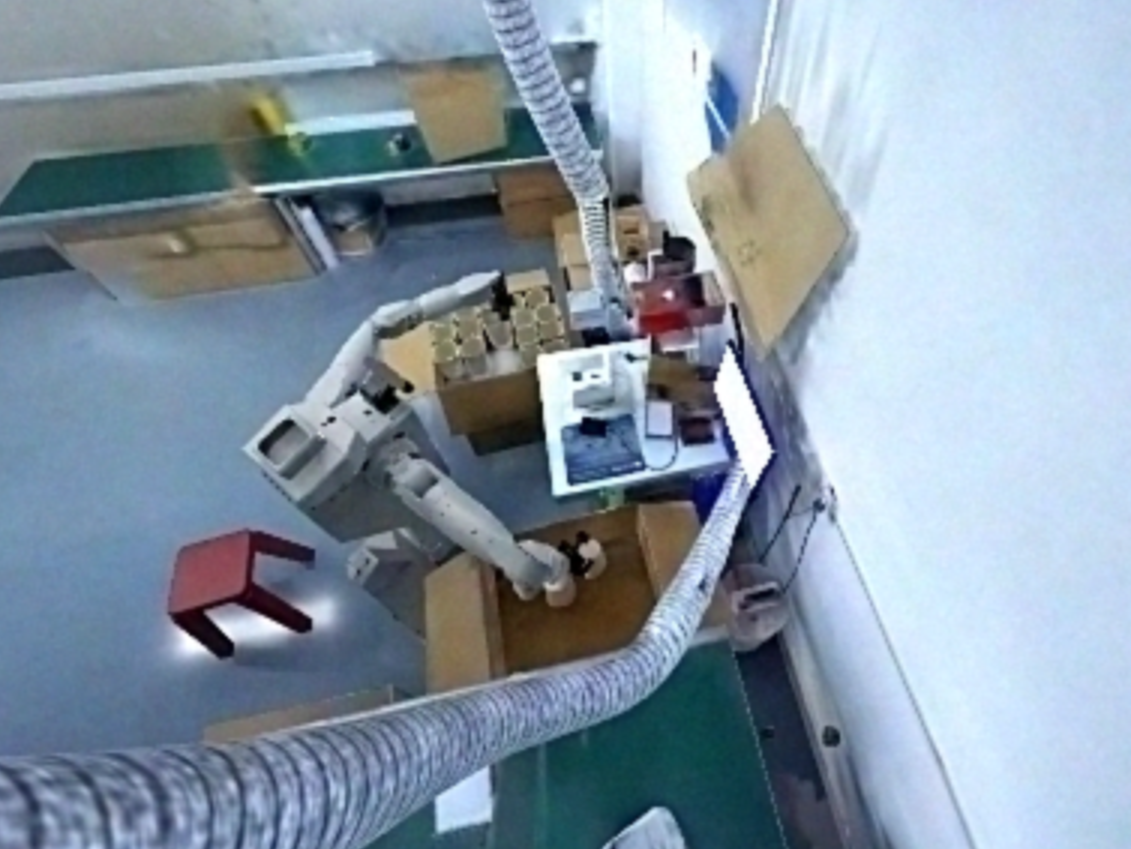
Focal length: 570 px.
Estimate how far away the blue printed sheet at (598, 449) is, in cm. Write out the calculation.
Physical size ≈ 28.4 cm
Endpoints: (564, 457), (638, 442)
Size in pixels = √((638 − 564)² + (457 − 442)²) = 76 px
Distance = focal length × physical size ÷ size in pixels = 570 × 28.4 ÷ 76 = 213.0 cm
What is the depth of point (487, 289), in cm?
225.7
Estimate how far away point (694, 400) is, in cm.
223.3
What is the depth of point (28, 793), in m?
0.234
